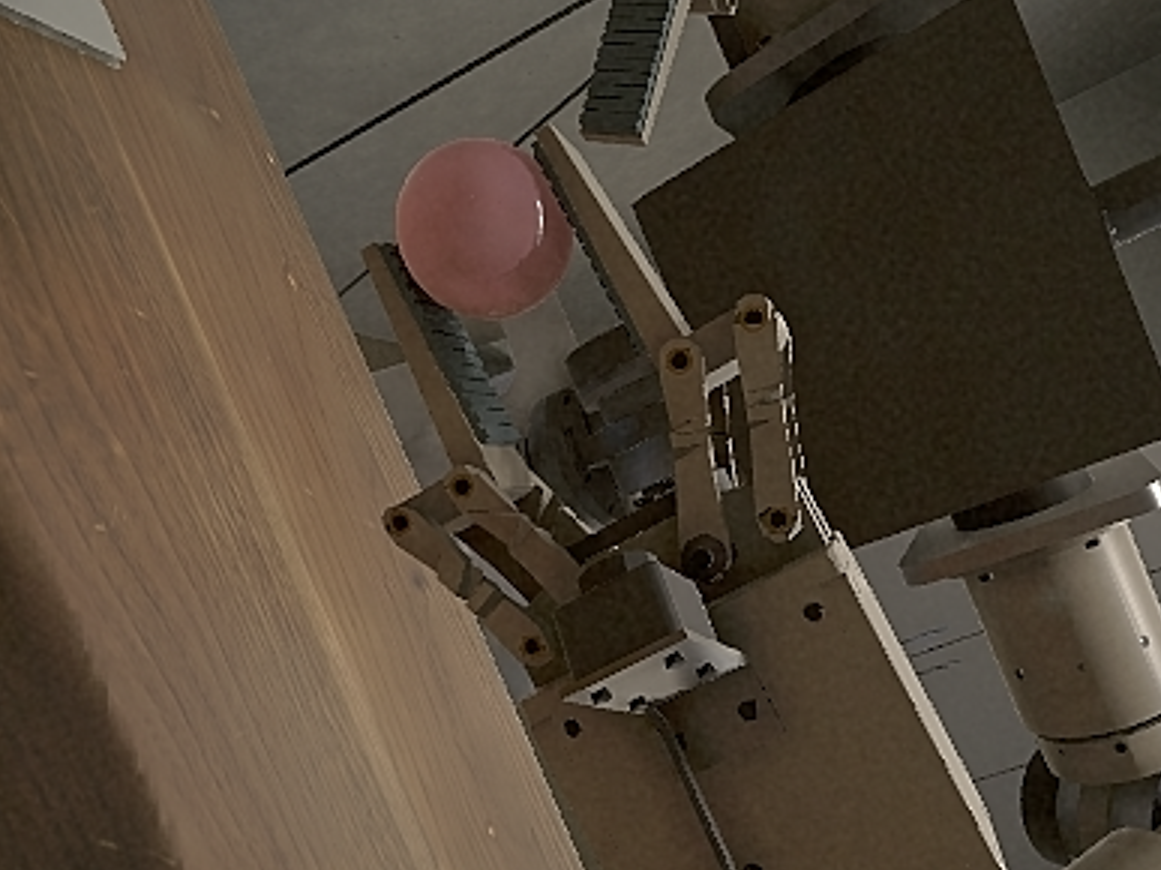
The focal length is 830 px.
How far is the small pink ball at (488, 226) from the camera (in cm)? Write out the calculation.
Actual size ≈ 3.8 cm
Edge pixels: (405, 268), (551, 195)
Size in the image = √((551 - 405)² + (268 - 195)²) = 163 px
Depth = focal length · actual size / size in the image = 830 · 3.8 / 163 = 19.3 cm
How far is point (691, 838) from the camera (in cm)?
18.6
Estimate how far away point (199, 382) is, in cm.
31.8
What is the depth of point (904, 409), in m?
0.546
